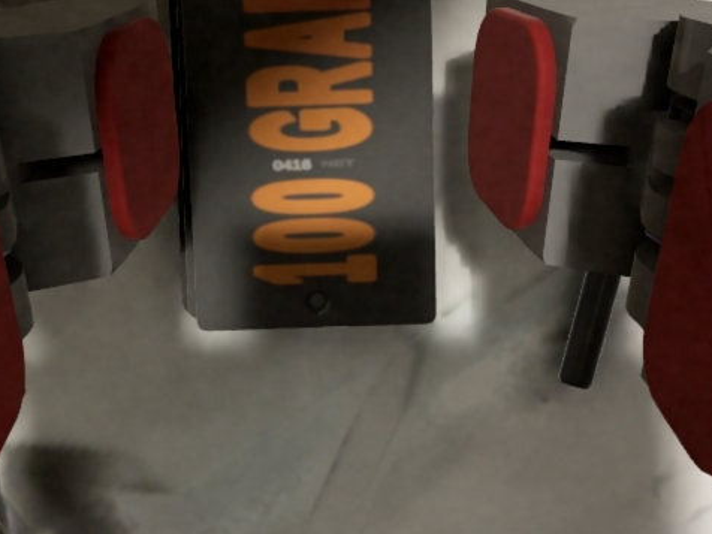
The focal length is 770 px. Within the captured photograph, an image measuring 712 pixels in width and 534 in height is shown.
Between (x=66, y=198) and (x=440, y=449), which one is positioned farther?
(x=440, y=449)

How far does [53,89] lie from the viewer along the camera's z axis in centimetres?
9.7

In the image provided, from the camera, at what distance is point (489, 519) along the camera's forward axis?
0.632 ft

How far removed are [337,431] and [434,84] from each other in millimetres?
87

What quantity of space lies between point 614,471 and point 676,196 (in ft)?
0.45

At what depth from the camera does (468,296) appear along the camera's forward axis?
0.19m

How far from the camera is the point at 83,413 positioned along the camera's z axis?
184 millimetres

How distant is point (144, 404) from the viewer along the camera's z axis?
185 mm

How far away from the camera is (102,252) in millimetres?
108

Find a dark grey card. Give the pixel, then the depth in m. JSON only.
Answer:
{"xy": [292, 100], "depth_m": 0.157}

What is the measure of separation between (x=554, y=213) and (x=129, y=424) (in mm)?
121

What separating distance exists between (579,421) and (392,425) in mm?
46

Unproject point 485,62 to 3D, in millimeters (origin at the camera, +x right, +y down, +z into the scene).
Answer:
(21, -33, 127)

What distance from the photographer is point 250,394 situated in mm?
187

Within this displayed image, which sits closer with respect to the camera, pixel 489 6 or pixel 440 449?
pixel 489 6

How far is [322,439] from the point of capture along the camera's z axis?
0.19 metres

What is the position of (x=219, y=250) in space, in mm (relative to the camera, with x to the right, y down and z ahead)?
(-28, -3, 158)

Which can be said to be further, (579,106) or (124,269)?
(124,269)
